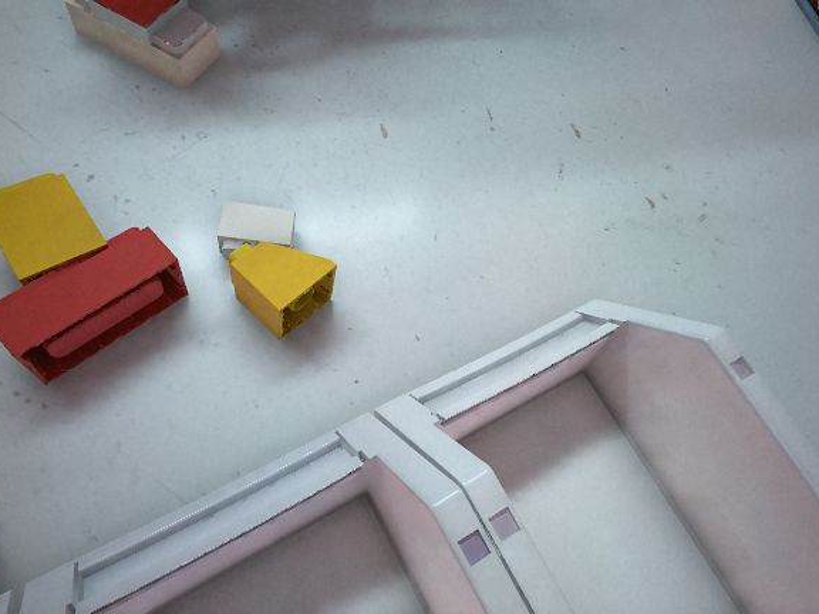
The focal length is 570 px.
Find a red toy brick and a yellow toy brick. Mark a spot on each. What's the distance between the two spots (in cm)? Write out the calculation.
Red toy brick: at (70, 313), depth ≈ 20.8 cm
Yellow toy brick: at (279, 303), depth ≈ 22.8 cm
Gap in the image plane ≈ 7.0 cm
Depth gap = 22.8 − 20.8 = 2.0 cm
Straight-line distance = √(gap in the image plane² + depth gap²) = √(7.0² + 2.0²) = 7.3 cm
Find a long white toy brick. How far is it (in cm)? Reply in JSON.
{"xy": [185, 63], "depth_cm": 29.0}
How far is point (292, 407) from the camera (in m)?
0.244
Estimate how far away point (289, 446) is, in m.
0.237
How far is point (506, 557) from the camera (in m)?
0.162
